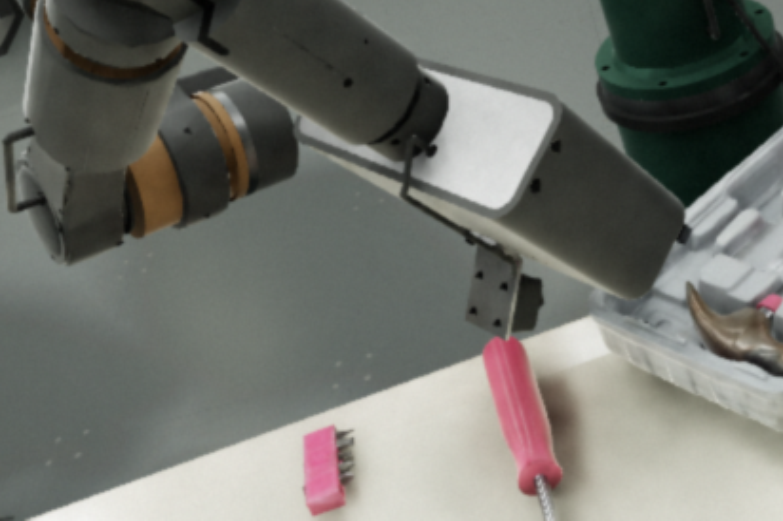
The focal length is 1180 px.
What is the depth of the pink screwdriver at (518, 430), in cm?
51.6
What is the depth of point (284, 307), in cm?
205.2
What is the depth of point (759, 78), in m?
0.84
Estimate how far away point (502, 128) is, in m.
0.41
